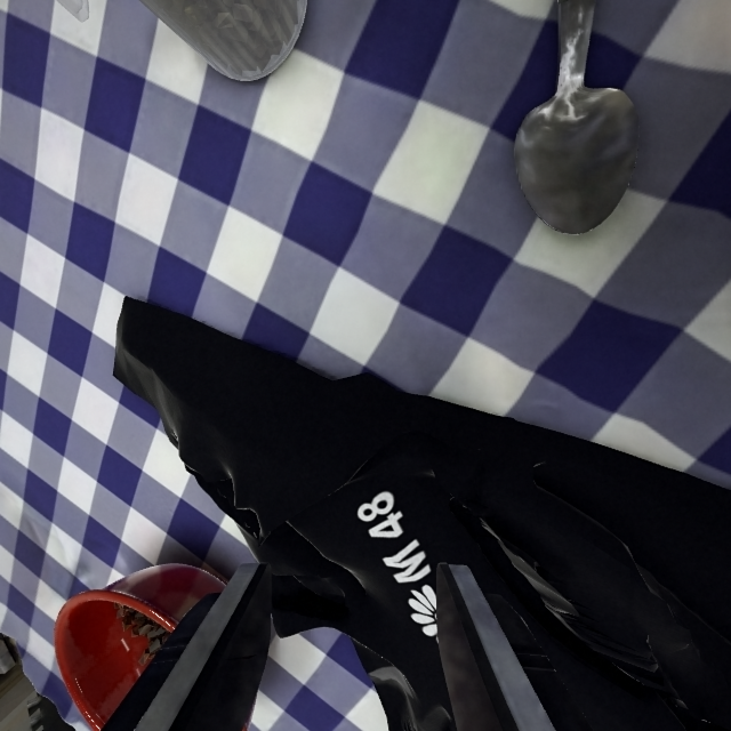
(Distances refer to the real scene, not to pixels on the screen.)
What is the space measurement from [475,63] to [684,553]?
250 mm

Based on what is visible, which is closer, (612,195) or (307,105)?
(612,195)

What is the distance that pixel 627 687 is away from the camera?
0.134 metres

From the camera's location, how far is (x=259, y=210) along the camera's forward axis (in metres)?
0.162

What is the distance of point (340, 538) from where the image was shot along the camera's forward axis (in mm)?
159

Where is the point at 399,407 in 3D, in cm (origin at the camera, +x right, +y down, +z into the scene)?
(1.9, 2.3, 15.3)

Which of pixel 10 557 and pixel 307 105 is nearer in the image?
pixel 307 105

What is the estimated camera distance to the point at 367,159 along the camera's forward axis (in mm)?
143

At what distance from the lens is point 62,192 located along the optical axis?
0.196 m

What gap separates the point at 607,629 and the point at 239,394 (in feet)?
0.748

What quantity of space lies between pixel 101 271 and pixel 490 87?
269mm

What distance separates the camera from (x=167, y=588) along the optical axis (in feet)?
0.604

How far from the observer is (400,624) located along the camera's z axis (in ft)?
0.521

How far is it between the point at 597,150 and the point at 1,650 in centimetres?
187.1

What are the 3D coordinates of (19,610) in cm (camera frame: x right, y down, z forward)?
(-40.6, 28.8, 32.0)

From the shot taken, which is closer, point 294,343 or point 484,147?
point 484,147

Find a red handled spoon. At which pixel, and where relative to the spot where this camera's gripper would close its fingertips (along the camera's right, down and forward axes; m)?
(572, 161), offset (0.092, -0.145, 0.050)

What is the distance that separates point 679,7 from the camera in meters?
0.106
